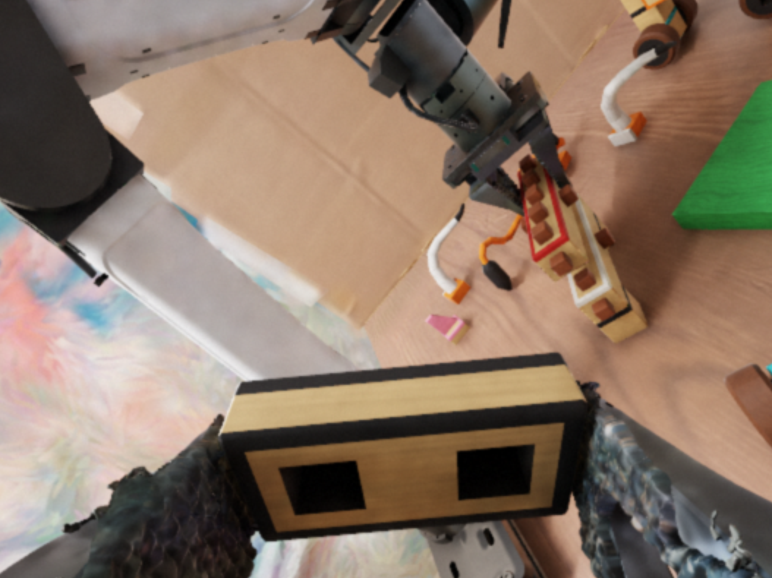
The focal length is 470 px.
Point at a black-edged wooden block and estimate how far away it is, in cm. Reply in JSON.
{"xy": [407, 425], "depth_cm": 8.0}
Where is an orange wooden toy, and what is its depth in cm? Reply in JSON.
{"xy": [497, 271], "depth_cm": 57.8}
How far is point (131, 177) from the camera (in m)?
0.259
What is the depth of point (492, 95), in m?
0.385
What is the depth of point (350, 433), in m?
0.081
